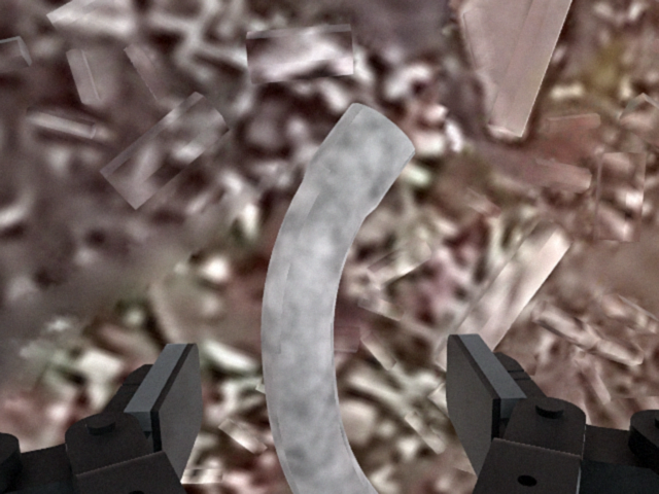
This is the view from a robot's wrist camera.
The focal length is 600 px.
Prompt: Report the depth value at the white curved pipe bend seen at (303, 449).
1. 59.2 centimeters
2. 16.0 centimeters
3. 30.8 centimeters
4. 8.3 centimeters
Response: 2.

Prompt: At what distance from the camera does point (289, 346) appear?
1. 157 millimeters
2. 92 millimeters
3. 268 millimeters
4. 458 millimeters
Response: 1.

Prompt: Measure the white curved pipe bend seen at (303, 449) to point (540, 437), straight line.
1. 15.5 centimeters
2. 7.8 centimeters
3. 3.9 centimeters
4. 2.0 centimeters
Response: 2.

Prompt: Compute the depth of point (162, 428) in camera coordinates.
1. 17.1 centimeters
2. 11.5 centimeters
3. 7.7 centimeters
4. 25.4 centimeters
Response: 2.

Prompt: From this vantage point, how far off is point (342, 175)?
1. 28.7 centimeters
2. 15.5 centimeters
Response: 2.

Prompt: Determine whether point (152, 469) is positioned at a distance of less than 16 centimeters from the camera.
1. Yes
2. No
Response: 1.

